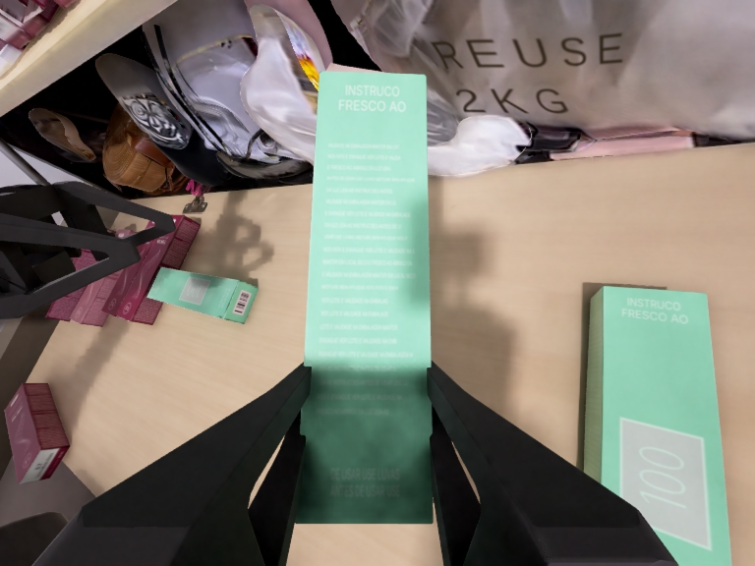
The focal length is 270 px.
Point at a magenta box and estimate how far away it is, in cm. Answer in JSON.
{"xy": [162, 247], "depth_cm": 40.7}
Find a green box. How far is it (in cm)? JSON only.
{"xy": [215, 298], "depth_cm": 31.7}
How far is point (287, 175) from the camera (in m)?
0.39
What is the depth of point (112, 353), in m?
0.42
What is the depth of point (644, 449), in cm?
14.0
